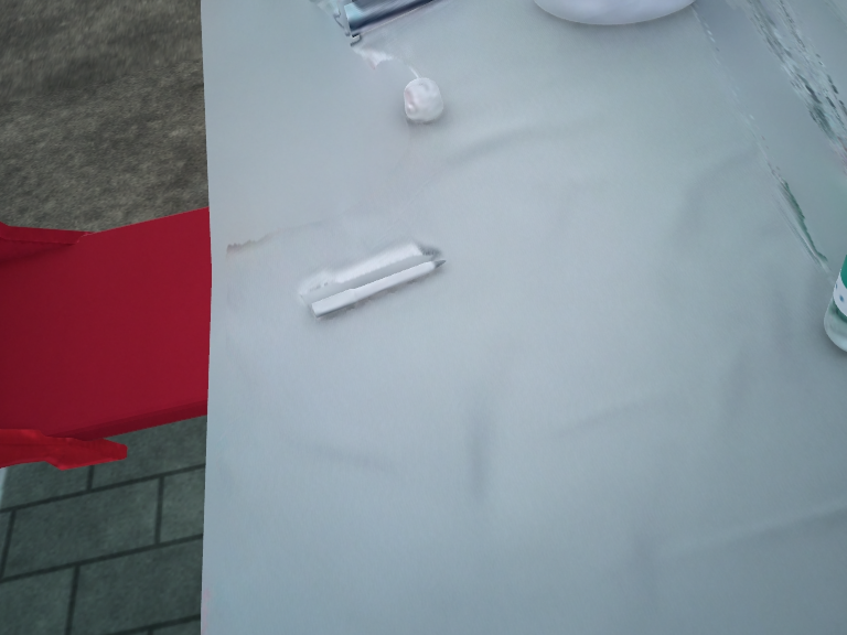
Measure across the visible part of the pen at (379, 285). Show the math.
Physical size ~ 13.9 cm
Edge pixels: (313, 311), (445, 260)
Size in pixels = sqrt((445 - 313)**2 + (311 - 260)**2) = 142 px
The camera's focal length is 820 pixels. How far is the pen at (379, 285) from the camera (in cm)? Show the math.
Distance from the camera = focal length * physical size / size in pixels = 820 * 13.9 / 142 = 80.3 cm
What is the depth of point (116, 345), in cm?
112.0
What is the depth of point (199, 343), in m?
1.097
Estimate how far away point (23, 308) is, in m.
1.203
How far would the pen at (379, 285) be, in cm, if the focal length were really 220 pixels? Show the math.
Distance from the camera = focal length * physical size / size in pixels = 220 * 13.9 / 142 = 21.5 cm
